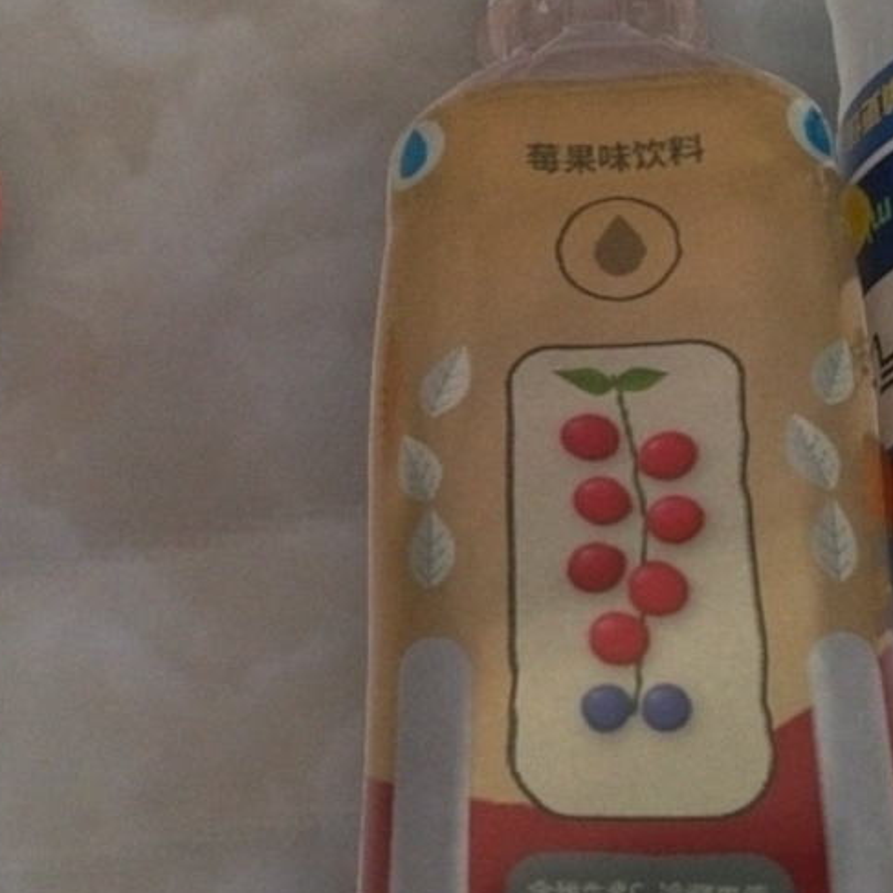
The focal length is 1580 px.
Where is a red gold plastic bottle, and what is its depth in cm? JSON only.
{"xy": [569, 376], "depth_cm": 18.5}
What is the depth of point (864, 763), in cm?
16.5
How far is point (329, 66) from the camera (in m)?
0.276
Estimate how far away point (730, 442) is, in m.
0.179
